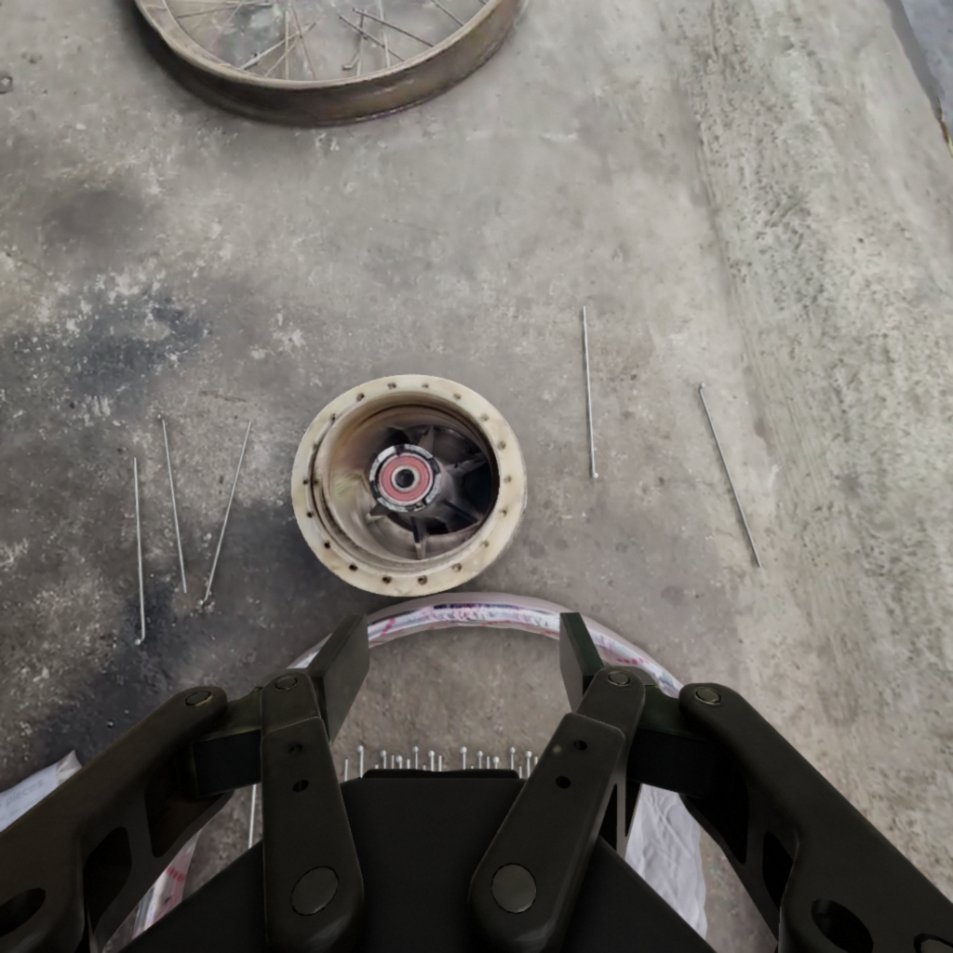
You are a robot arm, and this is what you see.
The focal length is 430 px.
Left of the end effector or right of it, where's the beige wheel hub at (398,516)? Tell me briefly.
From what I can see, left.
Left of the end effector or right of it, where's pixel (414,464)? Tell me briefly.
From what I can see, left.
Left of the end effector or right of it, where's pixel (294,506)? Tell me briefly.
From what I can see, left.
